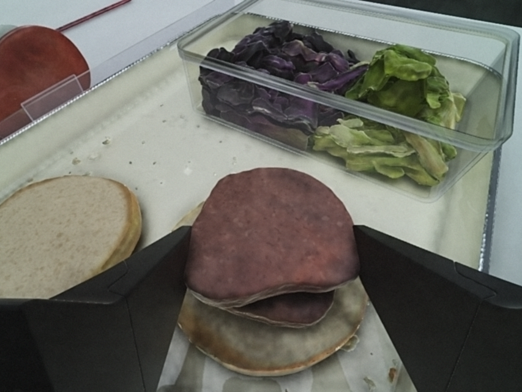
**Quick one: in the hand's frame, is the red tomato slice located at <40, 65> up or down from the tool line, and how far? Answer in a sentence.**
Aligning the fingers with the red tomato slice located at <40, 65>, as seen in the wrist camera, takes a vertical move of 6.8 centimeters up.

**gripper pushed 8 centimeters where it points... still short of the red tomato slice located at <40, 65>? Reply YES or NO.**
YES

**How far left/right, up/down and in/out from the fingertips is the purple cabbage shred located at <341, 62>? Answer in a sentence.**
To land the fingertips on the purple cabbage shred located at <341, 62>, translate the gripper 6.8 centimeters to the right, 7.4 centimeters up and 15.2 centimeters forward.

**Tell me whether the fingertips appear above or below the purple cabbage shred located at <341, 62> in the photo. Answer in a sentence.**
In the photo, the fingertips are below the purple cabbage shred located at <341, 62>.

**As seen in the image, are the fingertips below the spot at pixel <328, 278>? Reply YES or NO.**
NO.

